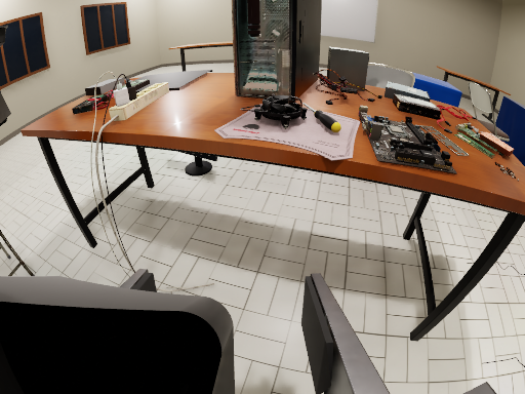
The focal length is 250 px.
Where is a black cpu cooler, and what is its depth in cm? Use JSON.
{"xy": [294, 112], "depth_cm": 51.1}
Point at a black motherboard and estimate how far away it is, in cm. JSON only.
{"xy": [386, 147], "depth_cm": 44.6}
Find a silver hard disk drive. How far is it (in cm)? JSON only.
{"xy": [412, 107], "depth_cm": 64.7}
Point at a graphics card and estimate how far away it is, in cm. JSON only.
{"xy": [482, 138], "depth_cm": 51.7}
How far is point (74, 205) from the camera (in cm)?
102.7
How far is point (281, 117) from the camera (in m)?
0.495
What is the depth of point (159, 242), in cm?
125.2
